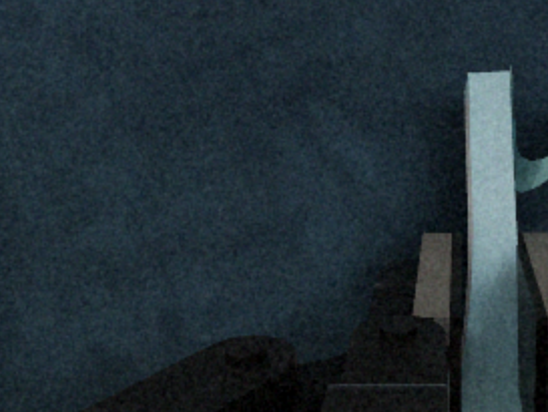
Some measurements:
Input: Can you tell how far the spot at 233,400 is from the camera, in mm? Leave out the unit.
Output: 98
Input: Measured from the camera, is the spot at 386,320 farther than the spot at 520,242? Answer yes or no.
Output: no
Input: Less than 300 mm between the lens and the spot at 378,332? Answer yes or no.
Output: yes
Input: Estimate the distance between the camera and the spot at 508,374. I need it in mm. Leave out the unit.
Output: 139
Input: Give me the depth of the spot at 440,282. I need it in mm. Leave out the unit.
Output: 127
